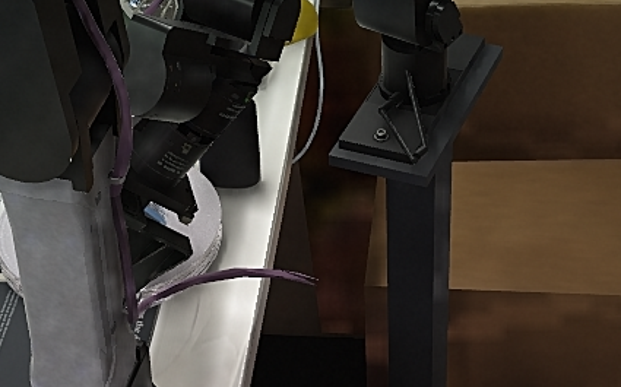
Estimate how far from the lens the point at (405, 307) is.
(1) 0.77m
(2) 1.50m
Answer: (2)
Need to know the nearer one: the point at (465, 154) or the point at (352, 161).
(1) the point at (465, 154)
(2) the point at (352, 161)
Answer: (2)
From the camera's viewpoint, is the point at (249, 270) closer in than the point at (561, 248)?
(1) Yes
(2) No
Answer: (1)
